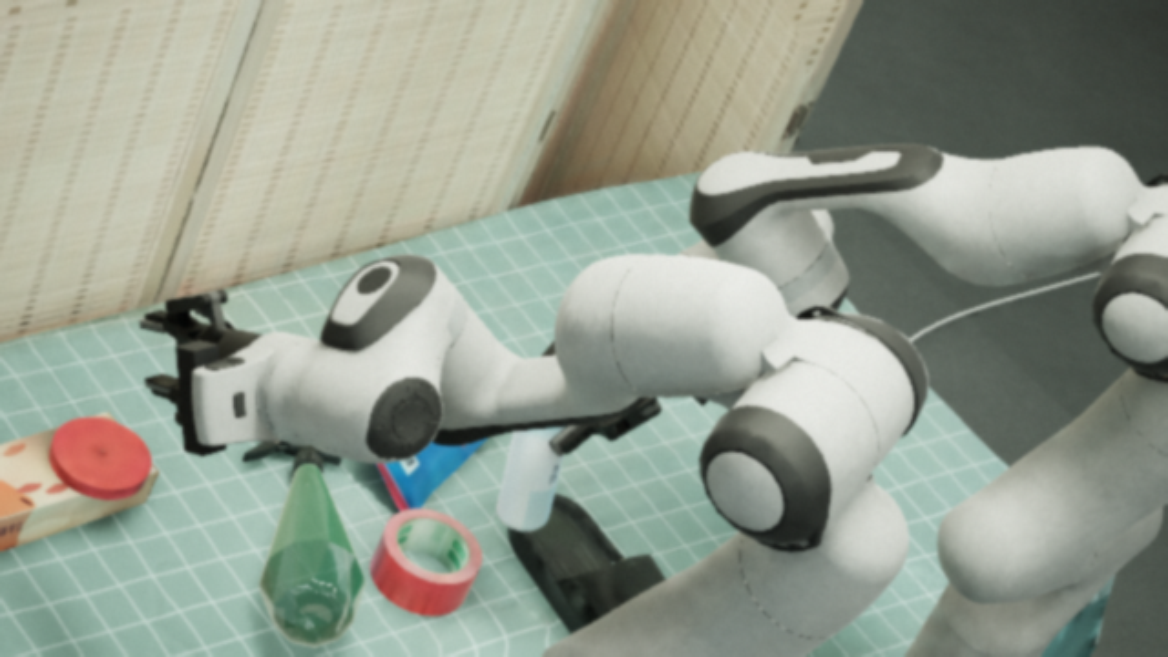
Compared to 0.6 ft, is the red tape roll wider? Answer yes or no.
Answer: No.
Distance of the green spray bottle @ (300, 552) from the lens in feet? Number only.
Answer: 9.7
Width across the red round lid, please. Give it in feet. Number only.
Answer: 0.3
Set the gripper width for the green spray bottle @ (300, 552): how wide is it in feet? Number only.
Answer: 0.3
Find the distance between the can @ (539, 477) and the green spray bottle @ (300, 552). Give it in feet. Number only.
Answer: 0.8
Where along the depth axis is the red tape roll, counting from the camera in feet? Number only.
Answer: 10.0
